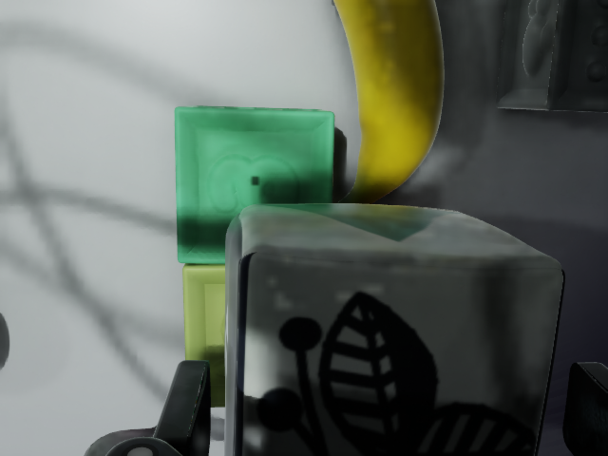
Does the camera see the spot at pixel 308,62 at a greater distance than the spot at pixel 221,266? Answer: yes
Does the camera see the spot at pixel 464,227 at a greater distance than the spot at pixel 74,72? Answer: no
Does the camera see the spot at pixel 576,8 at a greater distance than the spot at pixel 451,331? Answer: yes
